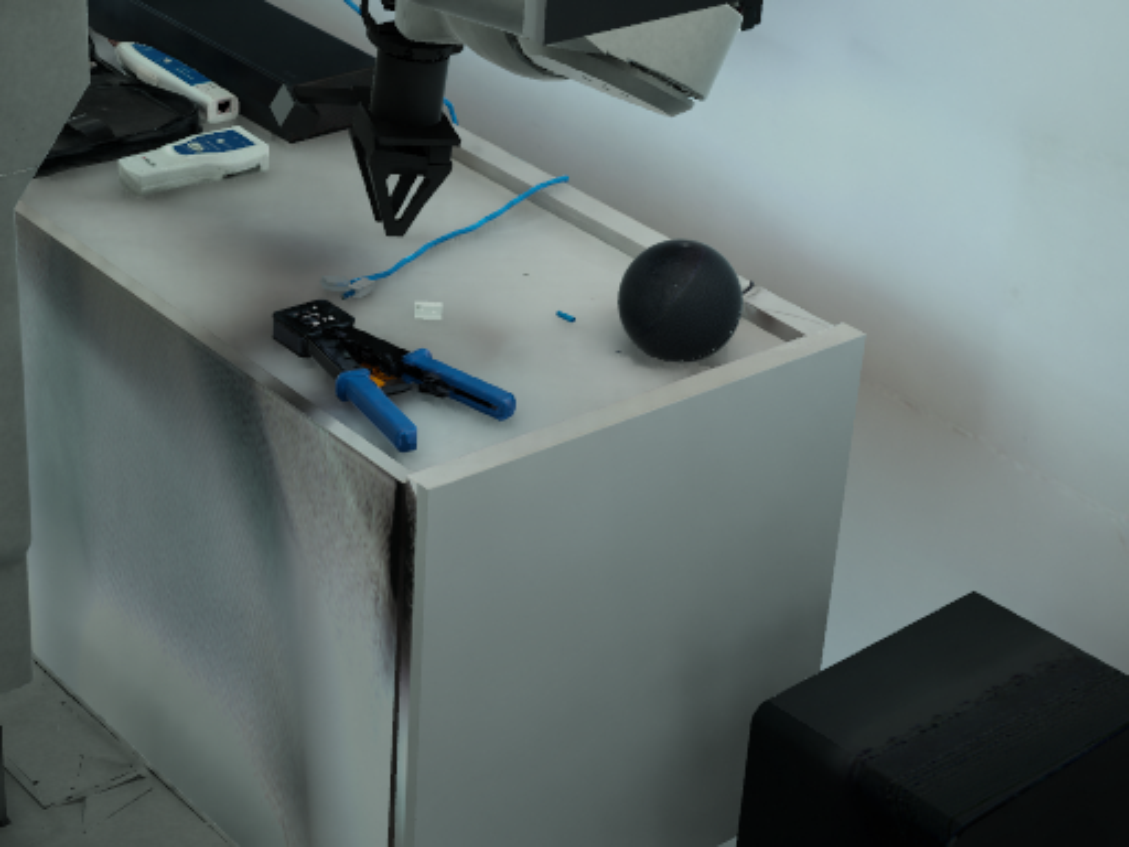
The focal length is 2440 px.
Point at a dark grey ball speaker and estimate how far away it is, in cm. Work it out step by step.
Pixel: (689, 292)
Edges: (617, 301), (743, 301)
Apparent size = 743 - 617 = 126 px
Real size ~ 9.8 cm
Depth = focal length * real size / apparent size = 2440 * 9.8 / 126 = 189.8 cm
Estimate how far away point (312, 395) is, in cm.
184.0
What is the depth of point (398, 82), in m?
1.890
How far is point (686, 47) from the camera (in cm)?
143.7
